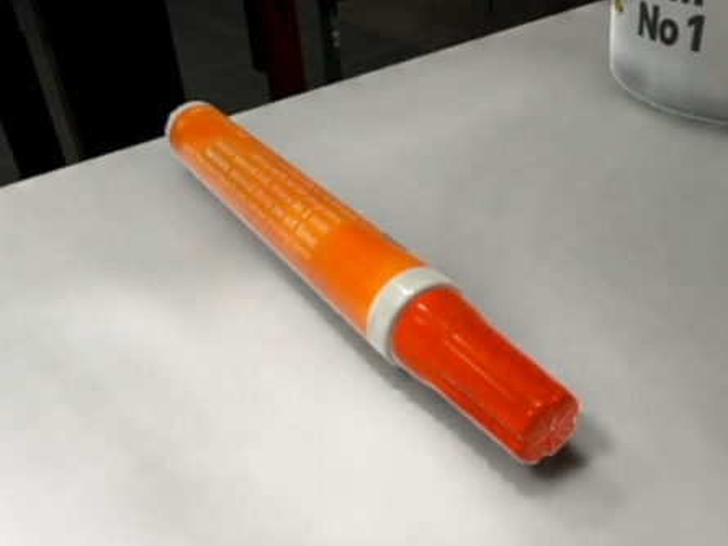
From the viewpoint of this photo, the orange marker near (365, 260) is 12 cm away.
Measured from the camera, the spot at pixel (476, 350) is 11 cm away.
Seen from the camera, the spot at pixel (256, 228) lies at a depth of 15 cm.
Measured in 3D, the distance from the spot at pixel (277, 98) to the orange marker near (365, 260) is 37 cm.
